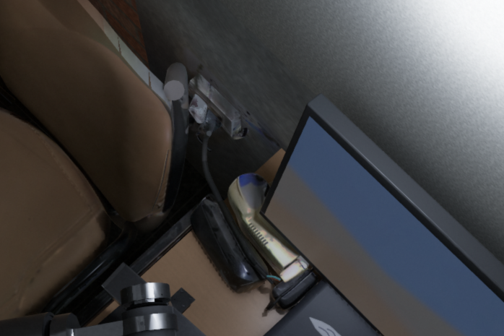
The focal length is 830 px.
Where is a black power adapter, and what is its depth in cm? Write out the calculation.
Pixel: (285, 303)
Opposite edges: (280, 307), (316, 276)
Size in pixels = √((316 − 280)² + (307 − 276)²) = 48 px
True size ≈ 7.5 cm
Depth = focal length × true size ÷ size in pixels = 830 × 7.5 ÷ 48 = 129.7 cm
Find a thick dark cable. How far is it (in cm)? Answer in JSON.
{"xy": [207, 176], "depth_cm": 133.4}
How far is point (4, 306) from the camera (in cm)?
157.0
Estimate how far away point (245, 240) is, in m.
1.325
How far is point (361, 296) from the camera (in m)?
1.175
